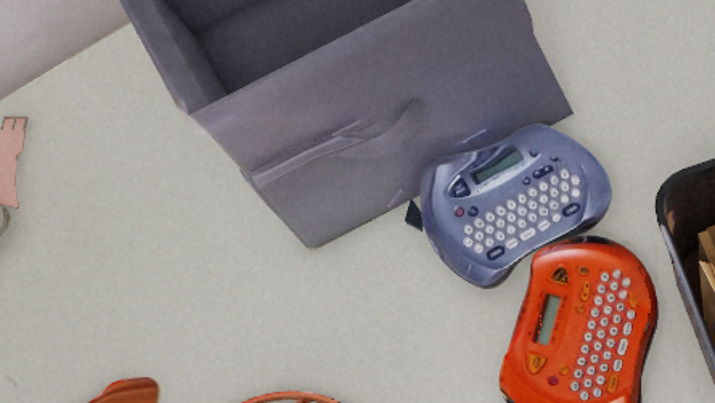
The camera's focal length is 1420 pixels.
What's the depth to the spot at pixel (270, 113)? roughly 114.1 cm
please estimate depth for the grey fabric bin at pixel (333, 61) roughly 111.9 cm
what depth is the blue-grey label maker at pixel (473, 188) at roughly 122.8 cm
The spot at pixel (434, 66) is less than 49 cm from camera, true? no
